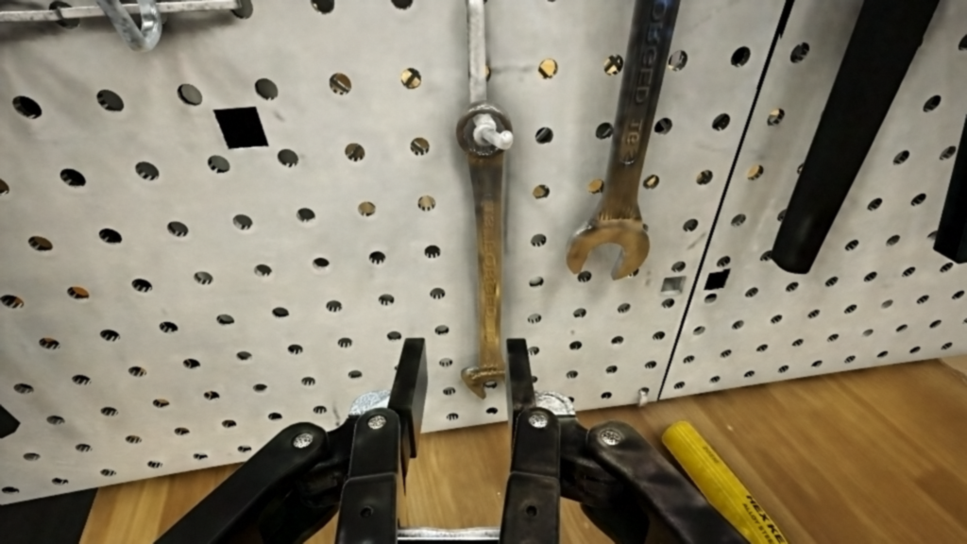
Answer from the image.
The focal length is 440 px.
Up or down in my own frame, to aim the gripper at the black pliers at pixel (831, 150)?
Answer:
In gripper coordinates, the vertical direction toward the black pliers at pixel (831, 150) is up.
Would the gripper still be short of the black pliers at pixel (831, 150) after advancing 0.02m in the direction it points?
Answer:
yes
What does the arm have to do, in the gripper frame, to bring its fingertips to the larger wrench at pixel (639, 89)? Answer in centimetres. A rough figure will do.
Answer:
In the gripper frame, the offset from the fingertips to the larger wrench at pixel (639, 89) is 6cm to the right, 9cm up and 2cm forward.
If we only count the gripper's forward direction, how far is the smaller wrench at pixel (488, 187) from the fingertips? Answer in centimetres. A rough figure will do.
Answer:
4cm forward.
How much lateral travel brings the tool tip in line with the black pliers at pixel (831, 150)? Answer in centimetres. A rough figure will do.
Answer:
14cm to the right, more or less.
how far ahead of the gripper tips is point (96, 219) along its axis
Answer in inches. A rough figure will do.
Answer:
Roughly 1in ahead of the tips.
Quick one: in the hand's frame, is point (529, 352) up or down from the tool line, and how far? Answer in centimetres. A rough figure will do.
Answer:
The up/down offset of point (529, 352) from the tool axis, in the gripper's frame, is 5cm down.
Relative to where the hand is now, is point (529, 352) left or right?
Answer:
Right, judging by the image.
